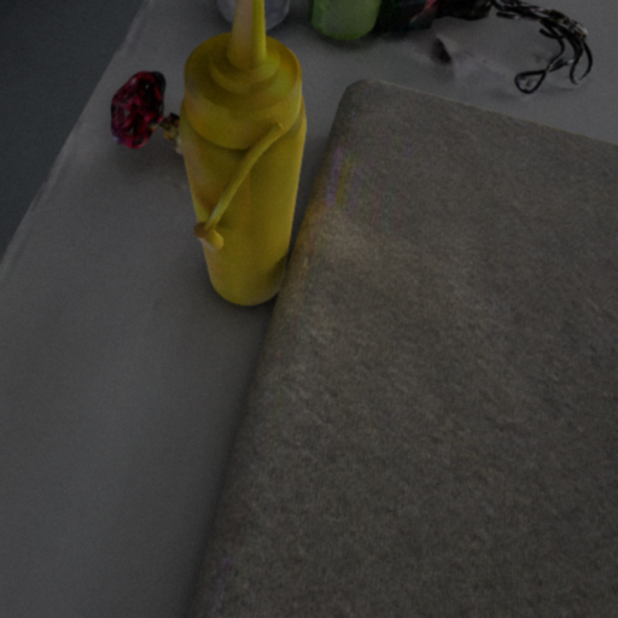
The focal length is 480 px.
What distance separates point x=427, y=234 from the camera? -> 0.259 meters from the camera.
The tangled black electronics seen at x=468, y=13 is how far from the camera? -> Looks like 0.400 meters.
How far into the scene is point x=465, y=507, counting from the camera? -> Roughly 0.207 meters from the viewpoint.
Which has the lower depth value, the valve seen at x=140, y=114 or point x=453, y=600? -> Point x=453, y=600 is in front.
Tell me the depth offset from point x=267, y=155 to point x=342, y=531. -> Point x=342, y=531 sits 0.031 meters further back.
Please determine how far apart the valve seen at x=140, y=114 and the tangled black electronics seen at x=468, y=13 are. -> Straight line: 0.289 meters.
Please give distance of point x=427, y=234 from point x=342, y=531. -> Straight line: 0.154 meters.
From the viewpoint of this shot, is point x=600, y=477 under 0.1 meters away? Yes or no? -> no
